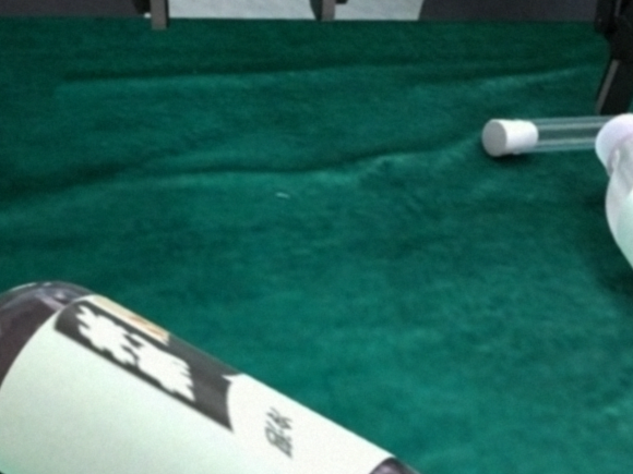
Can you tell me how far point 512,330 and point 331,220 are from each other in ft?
0.350

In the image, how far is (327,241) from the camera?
1.965 feet

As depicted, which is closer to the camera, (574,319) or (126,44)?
(574,319)

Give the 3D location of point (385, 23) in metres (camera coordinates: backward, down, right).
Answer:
(-0.859, -0.144, 0.047)

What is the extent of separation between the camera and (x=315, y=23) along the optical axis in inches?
32.69

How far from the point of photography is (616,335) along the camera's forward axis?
586 mm

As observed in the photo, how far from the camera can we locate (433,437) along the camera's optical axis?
490mm

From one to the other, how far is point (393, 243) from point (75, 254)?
156mm

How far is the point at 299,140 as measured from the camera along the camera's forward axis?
0.682m

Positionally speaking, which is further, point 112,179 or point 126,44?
point 126,44

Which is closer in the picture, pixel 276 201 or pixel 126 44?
pixel 276 201

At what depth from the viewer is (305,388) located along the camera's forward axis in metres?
0.498

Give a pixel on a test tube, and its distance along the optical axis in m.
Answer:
(563, 129), 0.732 m

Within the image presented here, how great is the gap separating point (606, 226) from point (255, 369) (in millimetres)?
259

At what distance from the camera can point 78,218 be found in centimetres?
56.6

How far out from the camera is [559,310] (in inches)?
23.37

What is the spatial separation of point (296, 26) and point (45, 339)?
1.531 feet

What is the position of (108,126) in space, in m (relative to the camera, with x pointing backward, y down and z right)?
(-0.646, -0.056, -0.105)

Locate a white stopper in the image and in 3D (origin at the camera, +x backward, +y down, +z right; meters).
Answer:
[499,133], at (-0.711, -0.058, 0.102)
